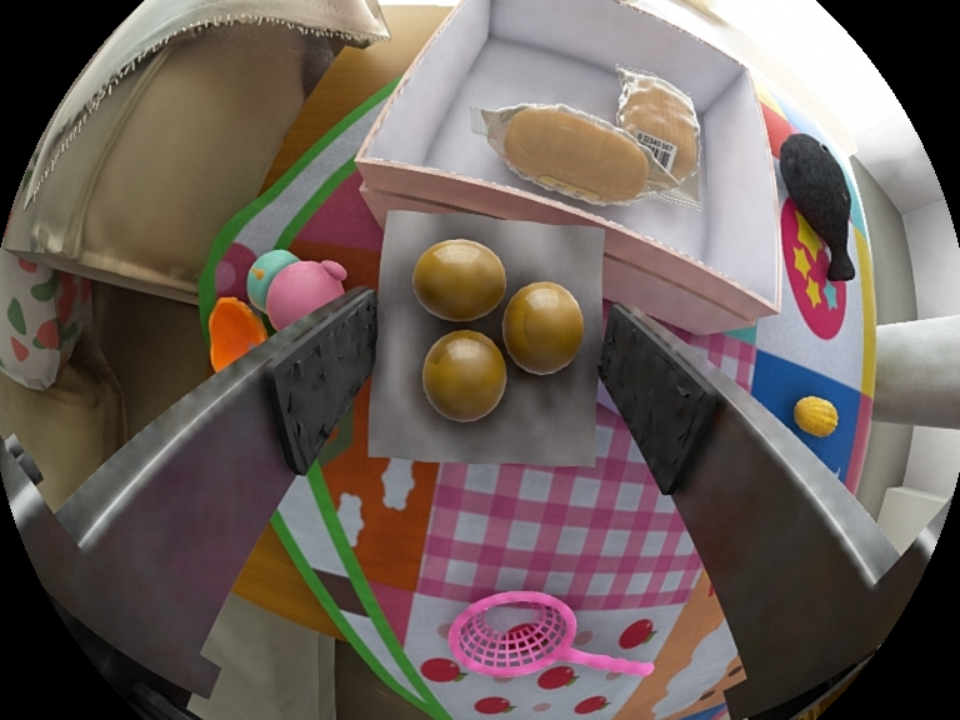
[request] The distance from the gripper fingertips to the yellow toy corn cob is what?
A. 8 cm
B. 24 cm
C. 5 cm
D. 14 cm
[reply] B
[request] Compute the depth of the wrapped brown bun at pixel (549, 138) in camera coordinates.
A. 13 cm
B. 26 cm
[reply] A
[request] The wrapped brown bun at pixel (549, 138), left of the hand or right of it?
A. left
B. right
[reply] B
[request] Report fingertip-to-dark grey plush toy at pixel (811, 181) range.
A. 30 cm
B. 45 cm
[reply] A
